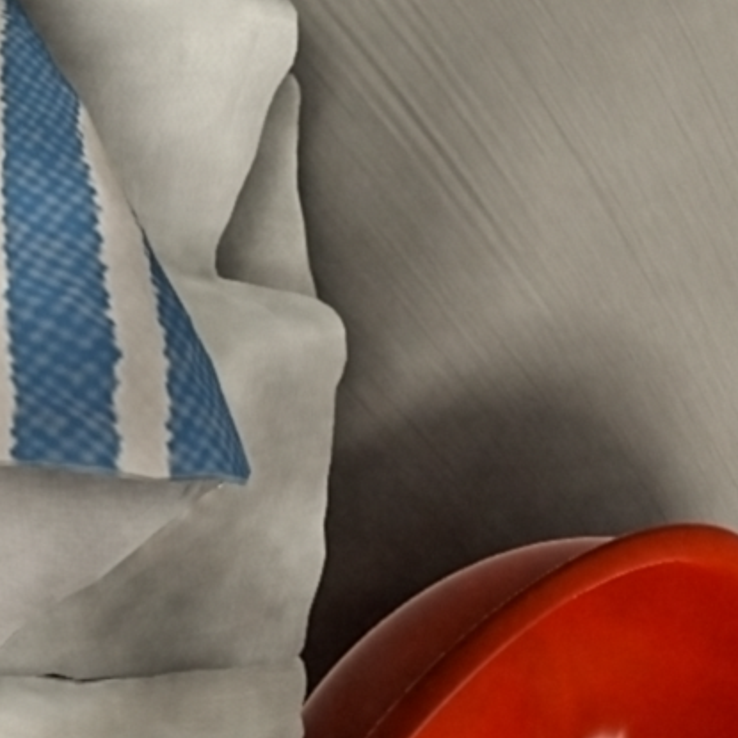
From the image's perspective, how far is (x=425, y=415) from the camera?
7.87 inches

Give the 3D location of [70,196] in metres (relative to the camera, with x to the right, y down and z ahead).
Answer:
(-0.030, -0.018, 0.088)

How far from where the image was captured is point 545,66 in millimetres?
201

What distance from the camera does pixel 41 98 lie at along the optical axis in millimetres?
92

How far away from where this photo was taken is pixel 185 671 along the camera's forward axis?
124 mm

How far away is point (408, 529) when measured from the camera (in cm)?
20.3

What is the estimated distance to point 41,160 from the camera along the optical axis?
8.8cm

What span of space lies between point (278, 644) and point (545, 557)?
0.06 metres

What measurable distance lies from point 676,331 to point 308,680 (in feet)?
0.45

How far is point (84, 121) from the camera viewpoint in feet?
0.31

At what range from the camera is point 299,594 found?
130 millimetres

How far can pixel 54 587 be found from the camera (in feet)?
0.30

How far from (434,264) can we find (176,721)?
11.1cm

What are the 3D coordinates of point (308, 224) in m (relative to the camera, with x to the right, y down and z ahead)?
(-0.011, -0.028, 0.176)

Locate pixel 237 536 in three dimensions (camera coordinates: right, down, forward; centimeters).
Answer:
(-1.7, 2.2, 11.7)
